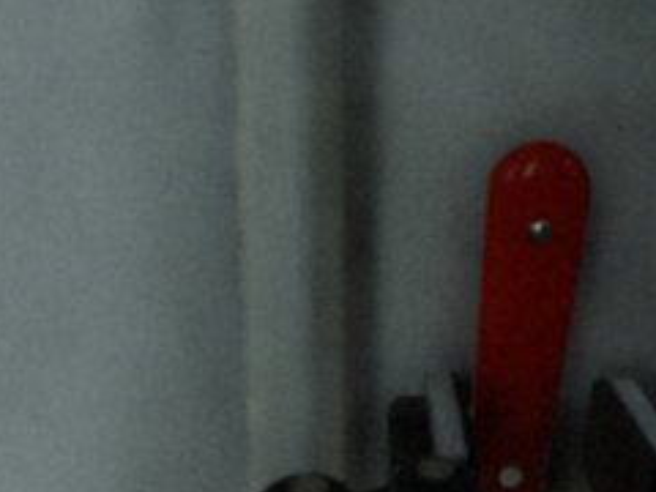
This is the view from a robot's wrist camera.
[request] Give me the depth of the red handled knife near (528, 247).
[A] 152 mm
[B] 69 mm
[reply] [A] 152 mm
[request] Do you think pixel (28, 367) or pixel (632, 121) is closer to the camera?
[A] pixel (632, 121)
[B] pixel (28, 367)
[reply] [A] pixel (632, 121)
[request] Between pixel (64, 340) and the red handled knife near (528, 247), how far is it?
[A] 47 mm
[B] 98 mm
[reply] [B] 98 mm
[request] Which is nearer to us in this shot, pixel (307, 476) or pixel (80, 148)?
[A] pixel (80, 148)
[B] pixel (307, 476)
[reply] [B] pixel (307, 476)
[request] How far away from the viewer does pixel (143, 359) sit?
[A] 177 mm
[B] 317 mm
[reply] [A] 177 mm
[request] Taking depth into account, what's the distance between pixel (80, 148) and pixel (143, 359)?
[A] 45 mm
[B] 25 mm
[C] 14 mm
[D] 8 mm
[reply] [A] 45 mm
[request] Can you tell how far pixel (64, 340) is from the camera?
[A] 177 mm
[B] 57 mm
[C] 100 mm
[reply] [A] 177 mm
